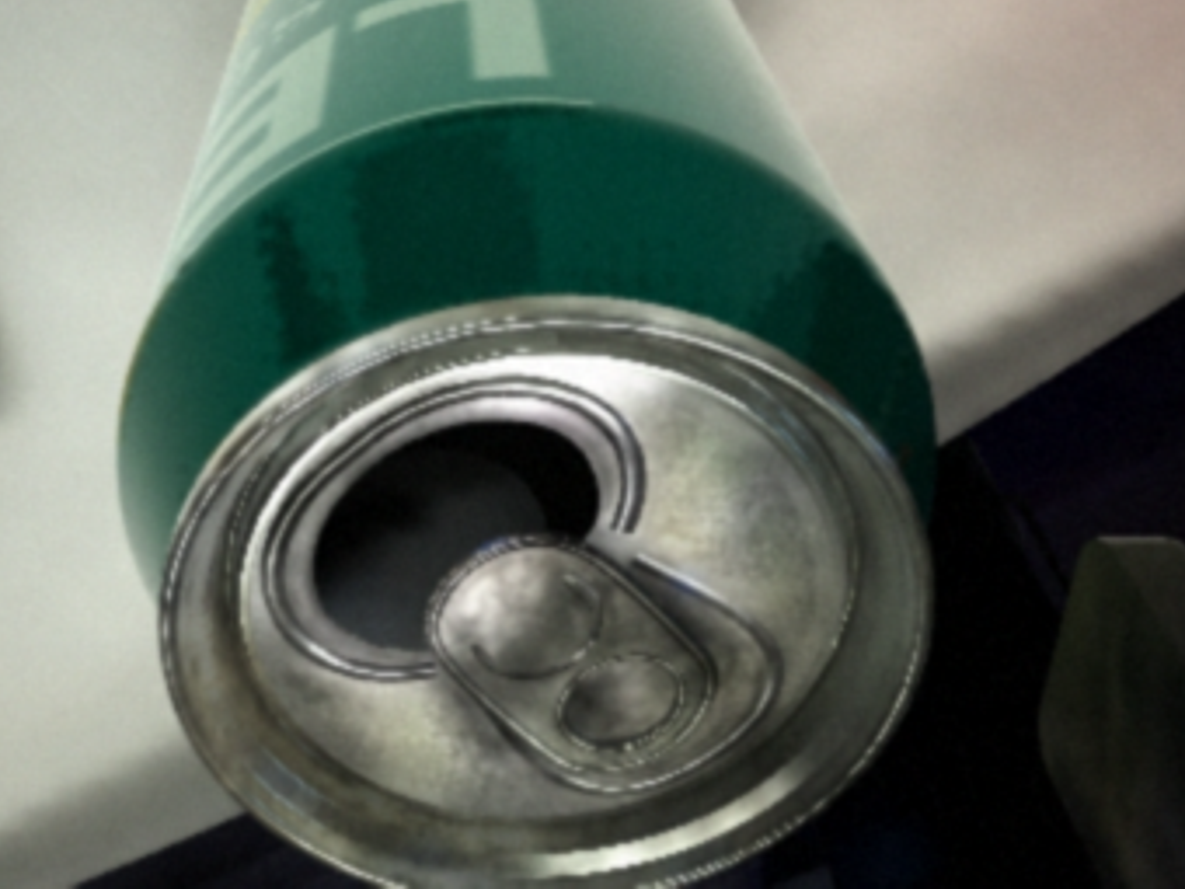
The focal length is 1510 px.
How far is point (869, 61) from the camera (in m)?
0.210
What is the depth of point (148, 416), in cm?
11.1
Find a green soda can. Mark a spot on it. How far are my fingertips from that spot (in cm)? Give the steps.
Where the fingertips would meet: at (492, 540), depth ≈ 12.7 cm
Green soda can: at (615, 531), depth ≈ 10.5 cm
Ahead = object depth - fingertip depth = 10.5 - 12.7 = -2.2 cm
Right of the fingertips ≈ 0.7 cm
Down from the fingertips ≈ -0.3 cm
Total distance = sqrt(ahead^2 + right^2 + down^2) = sqrt((-2.2)^2 + 0.7^2 + (-0.3)^2) = 2.3 cm
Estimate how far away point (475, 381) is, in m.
0.099
